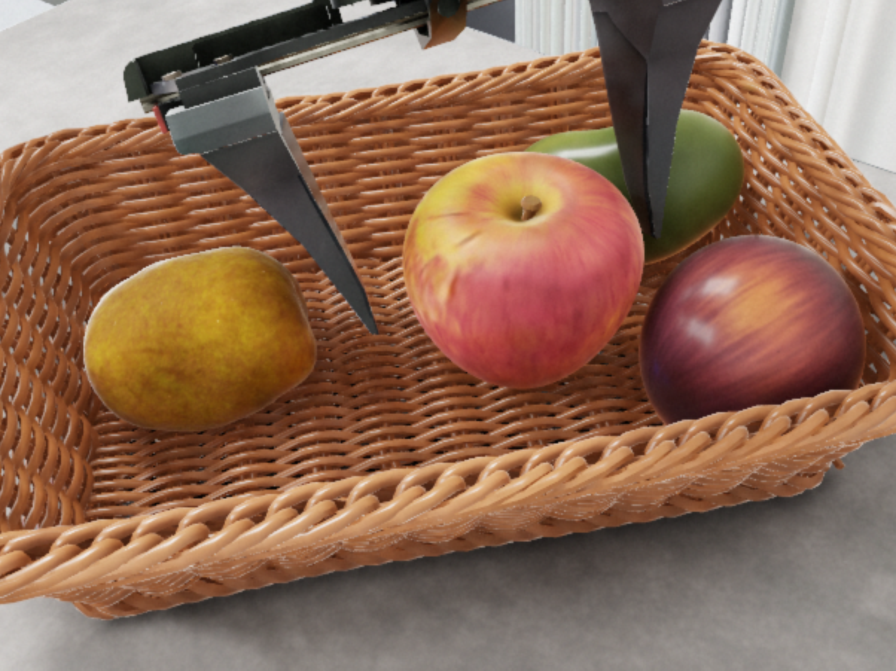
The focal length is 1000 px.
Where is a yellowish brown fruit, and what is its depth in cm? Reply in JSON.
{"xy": [221, 317], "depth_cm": 29.7}
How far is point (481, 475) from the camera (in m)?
0.242
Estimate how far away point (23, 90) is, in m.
0.523
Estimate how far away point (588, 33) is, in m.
1.416
